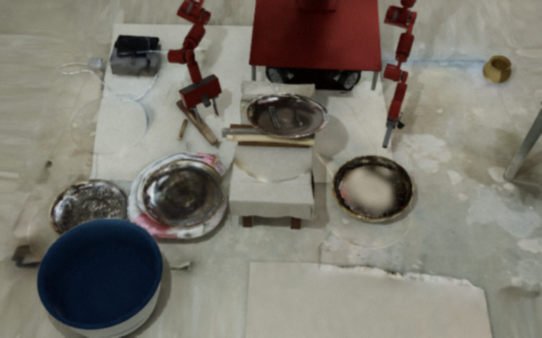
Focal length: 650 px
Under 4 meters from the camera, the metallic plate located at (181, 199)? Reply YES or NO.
YES
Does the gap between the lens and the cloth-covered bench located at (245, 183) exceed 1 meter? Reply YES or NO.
YES
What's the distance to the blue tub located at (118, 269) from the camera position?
2.44 meters
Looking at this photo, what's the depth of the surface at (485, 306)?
2.36 meters
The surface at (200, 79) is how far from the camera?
2.58 meters
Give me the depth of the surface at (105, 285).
2.40 meters
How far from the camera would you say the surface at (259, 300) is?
2.36 meters
